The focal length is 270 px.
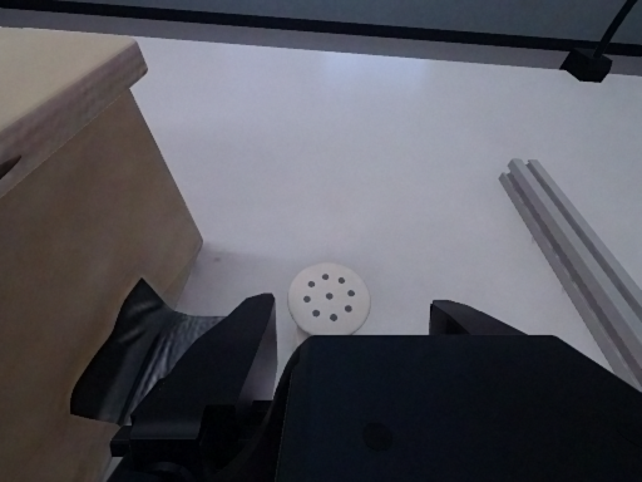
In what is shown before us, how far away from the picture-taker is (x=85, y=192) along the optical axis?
0.083m

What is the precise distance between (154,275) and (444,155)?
0.788 ft

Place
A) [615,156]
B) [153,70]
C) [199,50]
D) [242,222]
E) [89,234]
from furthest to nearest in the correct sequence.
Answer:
[199,50], [153,70], [615,156], [242,222], [89,234]

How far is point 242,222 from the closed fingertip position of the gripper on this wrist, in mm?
114

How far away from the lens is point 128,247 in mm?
103

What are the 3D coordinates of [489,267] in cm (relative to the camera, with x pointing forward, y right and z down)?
(16.6, 10.4, 1.7)

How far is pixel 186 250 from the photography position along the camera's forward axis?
0.147m

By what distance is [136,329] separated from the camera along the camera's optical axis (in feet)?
0.360

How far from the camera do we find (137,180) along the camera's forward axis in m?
0.105

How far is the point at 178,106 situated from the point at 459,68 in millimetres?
372

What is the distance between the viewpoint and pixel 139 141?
105mm

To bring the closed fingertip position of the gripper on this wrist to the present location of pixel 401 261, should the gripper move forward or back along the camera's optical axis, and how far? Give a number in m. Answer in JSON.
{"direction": "forward", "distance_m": 0.070}

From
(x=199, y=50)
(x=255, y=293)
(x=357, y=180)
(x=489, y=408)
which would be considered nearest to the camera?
(x=489, y=408)

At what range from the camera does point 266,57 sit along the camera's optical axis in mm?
374

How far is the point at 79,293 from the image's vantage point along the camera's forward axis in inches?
3.27

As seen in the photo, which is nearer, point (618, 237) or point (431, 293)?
point (431, 293)

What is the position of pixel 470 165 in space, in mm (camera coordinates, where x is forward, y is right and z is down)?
(234, 130, -66)

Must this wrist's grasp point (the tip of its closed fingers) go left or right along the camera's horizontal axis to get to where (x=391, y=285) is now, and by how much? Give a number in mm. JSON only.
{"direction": "right", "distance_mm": 30}

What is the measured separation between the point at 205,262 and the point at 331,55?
37.2cm

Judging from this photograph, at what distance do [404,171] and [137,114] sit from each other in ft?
0.608

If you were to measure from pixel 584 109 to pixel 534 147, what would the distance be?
0.437ft

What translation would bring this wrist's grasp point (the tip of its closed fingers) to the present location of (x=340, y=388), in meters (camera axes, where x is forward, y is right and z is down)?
(-0.075, -0.009, -0.020)

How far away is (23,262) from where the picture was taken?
67mm

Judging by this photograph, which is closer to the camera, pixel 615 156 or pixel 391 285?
pixel 391 285

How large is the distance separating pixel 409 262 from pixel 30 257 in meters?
0.161

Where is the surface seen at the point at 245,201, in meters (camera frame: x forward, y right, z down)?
(0.194, -0.055, -0.028)

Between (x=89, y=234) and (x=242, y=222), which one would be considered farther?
(x=242, y=222)
